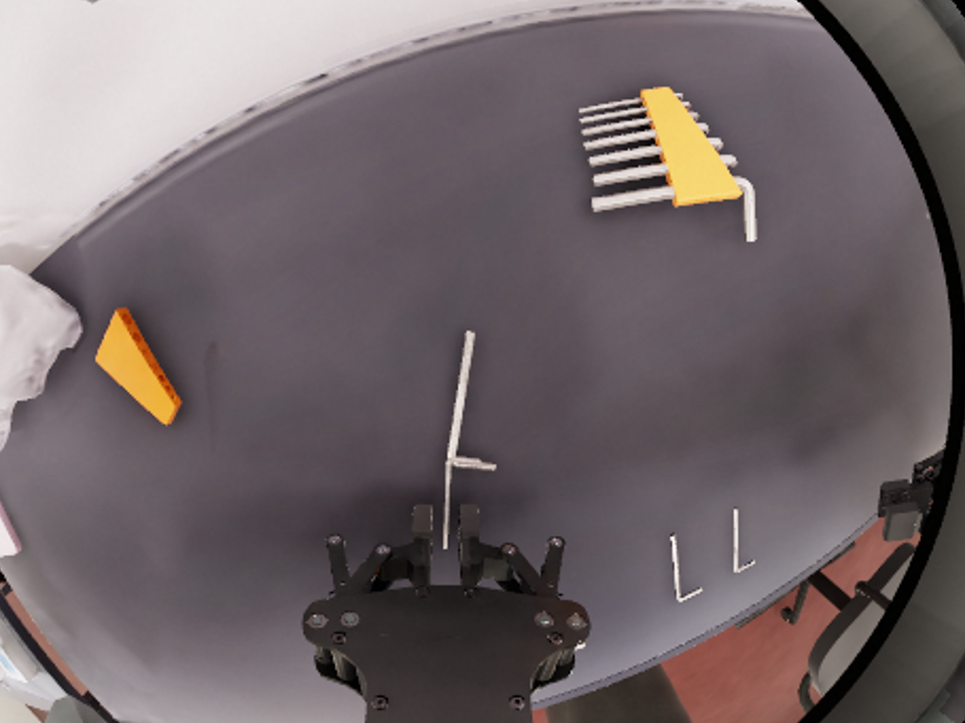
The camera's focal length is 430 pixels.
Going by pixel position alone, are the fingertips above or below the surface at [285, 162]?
Below.
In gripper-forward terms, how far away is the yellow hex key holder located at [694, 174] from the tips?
Approximately 2.5 cm.
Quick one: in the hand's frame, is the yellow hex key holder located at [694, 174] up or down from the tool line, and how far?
Up: 15.1 cm.
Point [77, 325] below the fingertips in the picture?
No.
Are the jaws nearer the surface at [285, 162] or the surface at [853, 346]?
The surface at [285, 162].
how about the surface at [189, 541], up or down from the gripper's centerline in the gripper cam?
Down.
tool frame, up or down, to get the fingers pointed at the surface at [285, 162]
Up.
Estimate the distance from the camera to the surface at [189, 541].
Approximately 20.9 cm.
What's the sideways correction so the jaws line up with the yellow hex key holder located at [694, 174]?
Right: 10.8 cm.
